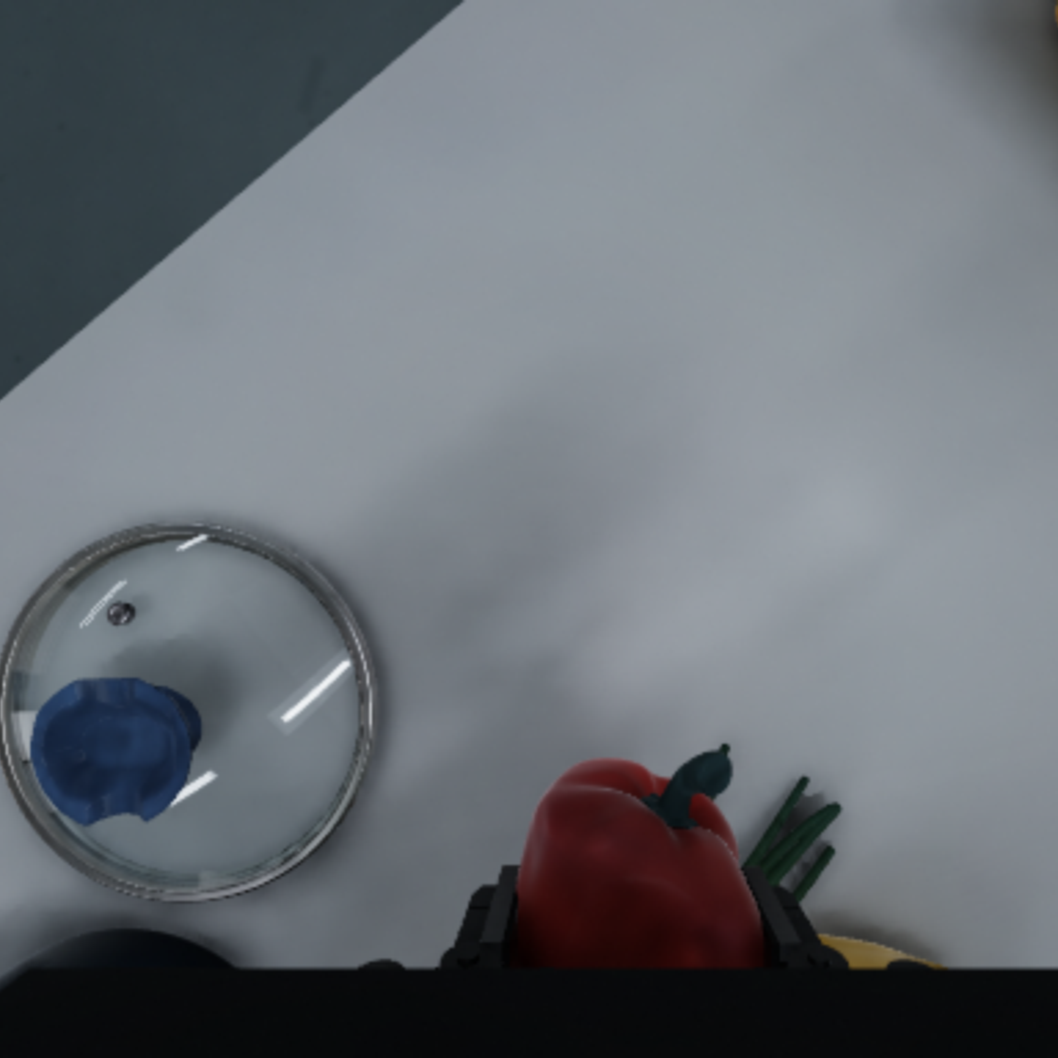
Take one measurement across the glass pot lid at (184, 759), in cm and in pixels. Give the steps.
Actual size ≈ 17.3 cm
Opposite edges: (184, 521), (184, 903)
Size in pixels = 903 - 521 = 382 px
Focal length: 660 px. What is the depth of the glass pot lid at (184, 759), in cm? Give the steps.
Distance from the camera = focal length · actual size / size in pixels = 660 · 17.3 / 382 = 29.9 cm
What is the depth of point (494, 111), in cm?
30.6
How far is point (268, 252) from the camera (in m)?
0.31
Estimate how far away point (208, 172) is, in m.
1.05
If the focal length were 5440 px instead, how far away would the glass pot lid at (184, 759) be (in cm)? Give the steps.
Distance from the camera = focal length · actual size / size in pixels = 5440 · 17.3 / 382 = 246.4 cm
